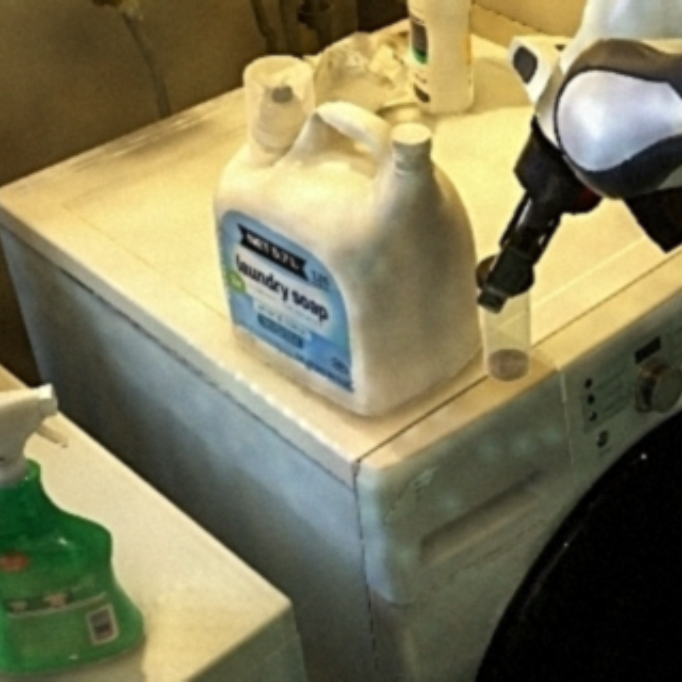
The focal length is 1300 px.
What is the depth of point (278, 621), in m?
1.103
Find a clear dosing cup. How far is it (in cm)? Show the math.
Position in the image: (286, 88)
Endpoints: (276, 55), (284, 146)
Span in the image = sqrt((284 - 276)^2 + (146 - 55)^2) = 91 px
True span: about 8.0 cm
Depth = focal length * true span / span in the image = 1300 * 8.0 / 91 = 114.3 cm
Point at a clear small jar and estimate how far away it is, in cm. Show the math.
Position in the image: (516, 325)
Endpoints: (483, 335), (530, 335)
Span in the image = 530 - 483 = 47 px
True span: about 4.0 cm
Depth = focal length * true span / span in the image = 1300 * 4.0 / 47 = 110.6 cm
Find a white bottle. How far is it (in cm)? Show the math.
Position in the image: (435, 45)
Endpoints: (409, 58), (472, 56)
Span in the image = sqrt((472 - 409)^2 + (58 - 56)^2) = 63 px
True span: about 7.9 cm
Depth = focal length * true span / span in the image = 1300 * 7.9 / 63 = 163.0 cm
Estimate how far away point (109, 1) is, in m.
1.721
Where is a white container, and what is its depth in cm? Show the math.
Position in the image: (397, 271)
Endpoints: (319, 107), (378, 415)
Span in the image = sqrt((378 - 319)^2 + (415 - 107)^2) = 314 px
True span: about 27.5 cm
Depth = focal length * true span / span in the image = 1300 * 27.5 / 314 = 113.9 cm
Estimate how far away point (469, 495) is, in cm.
120.0
